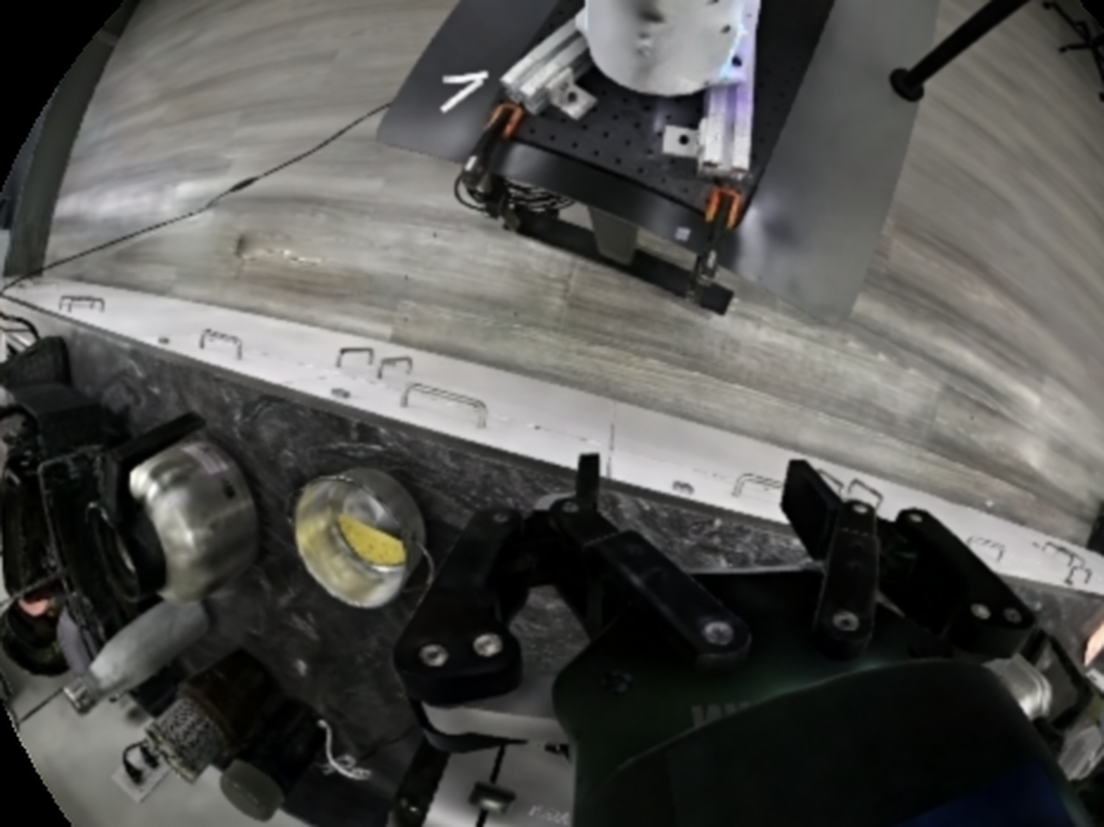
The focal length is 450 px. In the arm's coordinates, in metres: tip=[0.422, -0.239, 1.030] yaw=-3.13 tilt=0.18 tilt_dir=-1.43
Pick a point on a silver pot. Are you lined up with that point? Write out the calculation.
Silver pot: pixel (354, 494)
Going straight down, the gripper lands at: (630, 368)
Error right in the picture: about -0.273 m
Error up in the picture: about -0.082 m
Picture right, in the arm's axes = (cos(yaw), sin(yaw)) = (cos(-3.13), sin(-3.13)) = (-1.000, -0.012)
Picture up, in the arm's axes = (-sin(yaw), cos(yaw)) = (0.012, -1.000)
Move = error right * picture right + error up * picture up = -0.273 * (-1.000, -0.012) + (-0.082) * (0.012, -1.000) = (0.272, 0.085) m
Target = tip + move = (0.422, -0.239) + (0.272, 0.085) = (0.694, -0.154) m
Length of the move = sqrt(0.272^2 + 0.085^2) = 0.285 m
Lined up (within 0.02 m)? 0.285 >= 0.02, so no
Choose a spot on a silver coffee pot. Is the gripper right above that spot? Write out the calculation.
Silver coffee pot: pixel (197, 515)
Going straight down, the gripper lands at: (630, 368)
Error right in the picture: about -0.418 m
Error up in the picture: about -0.088 m
Picture right, in the arm's axes = (cos(yaw), sin(yaw)) = (cos(-3.13), sin(-3.13)) = (-1.000, -0.012)
Picture up, in the arm's axes = (-sin(yaw), cos(yaw)) = (0.012, -1.000)
Move = error right * picture right + error up * picture up = -0.418 * (-1.000, -0.012) + (-0.088) * (0.012, -1.000) = (0.417, 0.093) m
Target = tip + move = (0.422, -0.239) + (0.417, 0.093) = (0.839, -0.146) m
Length of the move = sqrt(0.417^2 + 0.093^2) = 0.427 m
Lined up (within 0.02 m)? 0.427 >= 0.02, so no
